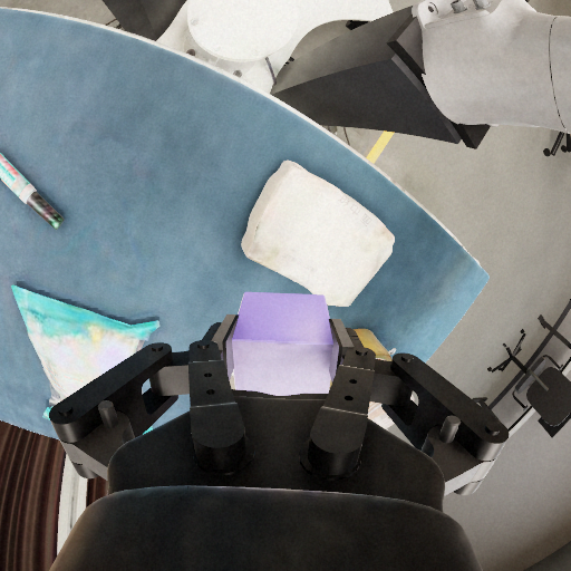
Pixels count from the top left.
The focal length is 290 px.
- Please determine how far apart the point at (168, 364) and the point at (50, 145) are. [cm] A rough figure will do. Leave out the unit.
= 23
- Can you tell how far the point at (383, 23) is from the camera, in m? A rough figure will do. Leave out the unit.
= 0.26
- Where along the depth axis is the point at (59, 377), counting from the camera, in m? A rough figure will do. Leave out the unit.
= 0.25
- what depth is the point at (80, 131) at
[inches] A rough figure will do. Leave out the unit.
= 7
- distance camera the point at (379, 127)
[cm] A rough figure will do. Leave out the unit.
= 42
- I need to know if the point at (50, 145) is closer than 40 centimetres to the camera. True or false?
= True
